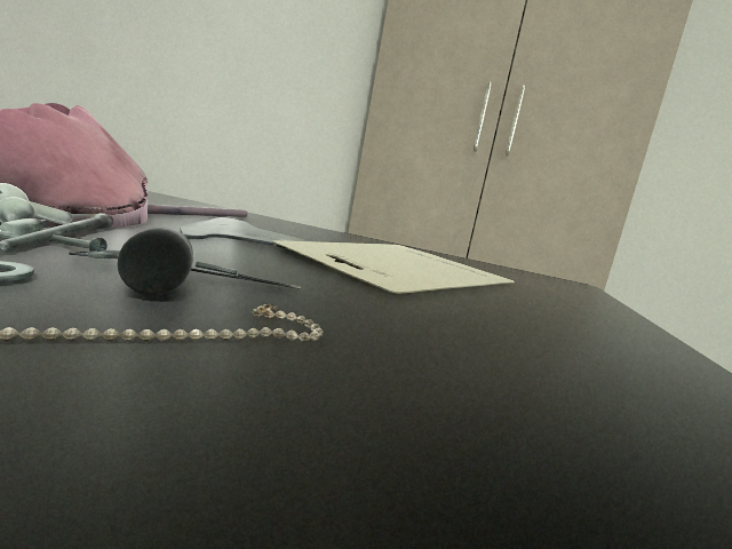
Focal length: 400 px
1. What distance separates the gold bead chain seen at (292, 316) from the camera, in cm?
About 11.2 cm.
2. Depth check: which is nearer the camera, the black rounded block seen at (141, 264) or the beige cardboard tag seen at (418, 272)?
The black rounded block.
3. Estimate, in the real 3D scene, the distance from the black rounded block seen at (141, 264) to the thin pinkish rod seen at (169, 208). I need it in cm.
About 19.2 cm.
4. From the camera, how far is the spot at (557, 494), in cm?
About 6.0 cm.
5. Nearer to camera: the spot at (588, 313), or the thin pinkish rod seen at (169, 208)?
The spot at (588, 313).
